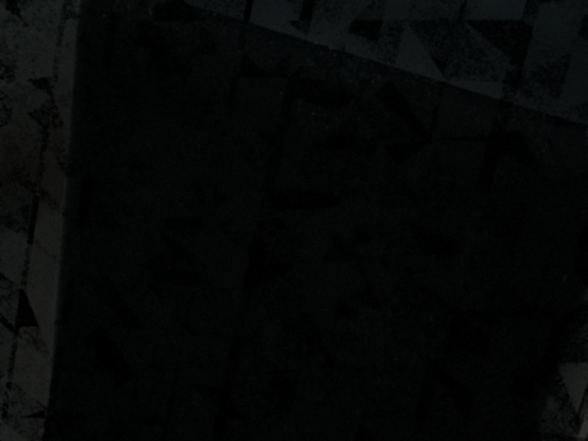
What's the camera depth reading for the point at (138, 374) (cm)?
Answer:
70.7
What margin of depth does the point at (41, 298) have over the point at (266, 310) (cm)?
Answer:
33.6
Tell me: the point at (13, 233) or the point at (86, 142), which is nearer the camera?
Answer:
point at (86, 142)
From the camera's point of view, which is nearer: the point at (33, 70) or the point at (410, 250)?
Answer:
point at (410, 250)
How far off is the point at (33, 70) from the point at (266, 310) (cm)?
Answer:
31.9
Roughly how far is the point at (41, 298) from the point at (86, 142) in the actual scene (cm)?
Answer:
34.0
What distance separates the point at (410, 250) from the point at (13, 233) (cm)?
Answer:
41.1
